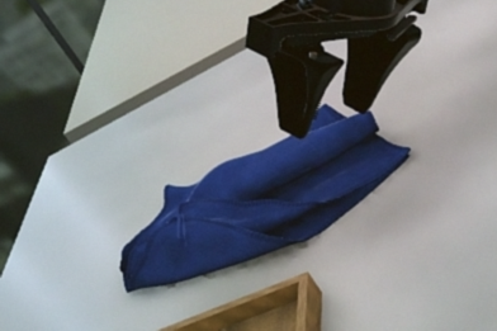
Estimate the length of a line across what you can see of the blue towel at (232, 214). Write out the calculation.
Physical span ≈ 29.6 cm
Edges: (121, 271), (382, 138)
Span in pixels = √((382 - 121)² + (271 - 138)²) = 293 px
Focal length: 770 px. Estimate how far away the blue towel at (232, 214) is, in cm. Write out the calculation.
Depth = focal length × physical span / span in pixels = 770 × 29.6 / 293 = 77.8 cm
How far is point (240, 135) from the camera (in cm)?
97.0
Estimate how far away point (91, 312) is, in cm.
78.5
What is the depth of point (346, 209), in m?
0.717
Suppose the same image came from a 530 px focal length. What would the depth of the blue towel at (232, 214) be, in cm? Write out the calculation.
Depth = focal length × physical span / span in pixels = 530 × 29.6 / 293 = 53.5 cm
